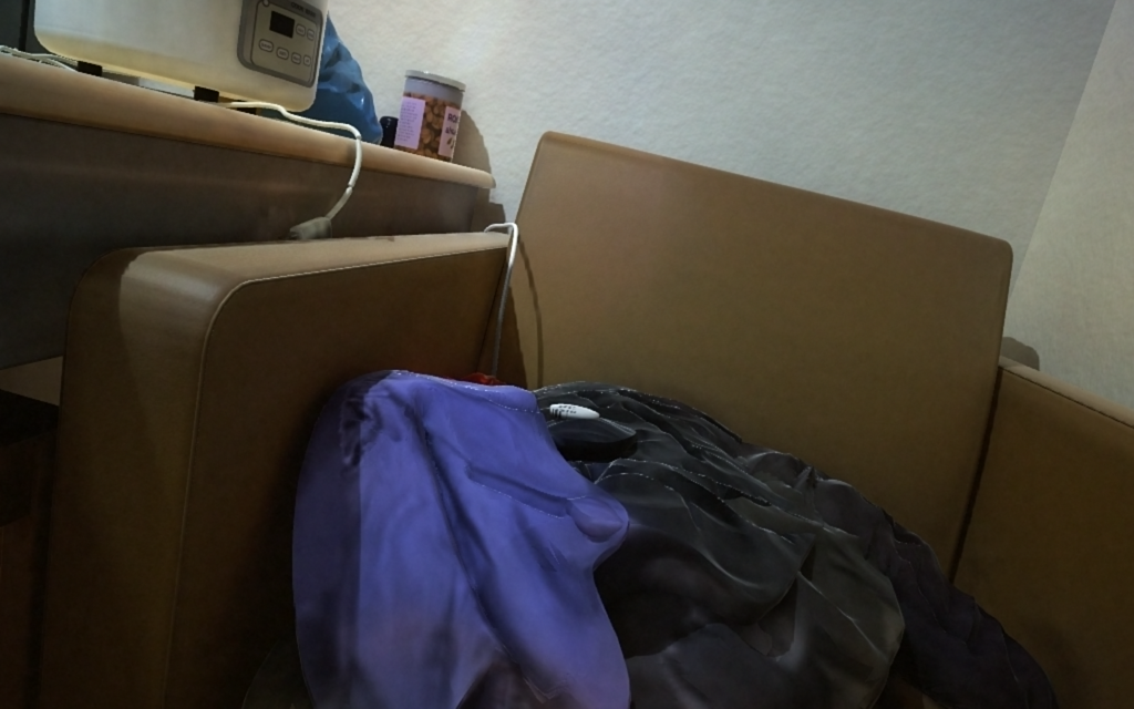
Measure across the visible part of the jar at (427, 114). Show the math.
Real size ≈ 8.5 cm
Opposite edges: (399, 109), (459, 121)
Size in pixels = √((459 - 399)² + (121 - 109)²) = 61 px
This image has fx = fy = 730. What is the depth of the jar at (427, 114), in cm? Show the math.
Depth = focal length × real size / size in pixels = 730 × 8.5 / 61 = 101.7 cm
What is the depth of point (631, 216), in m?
0.872
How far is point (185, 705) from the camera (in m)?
0.391
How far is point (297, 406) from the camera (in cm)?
43.5
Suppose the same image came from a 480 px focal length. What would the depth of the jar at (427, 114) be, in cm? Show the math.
Depth = focal length × real size / size in pixels = 480 × 8.5 / 61 = 66.9 cm
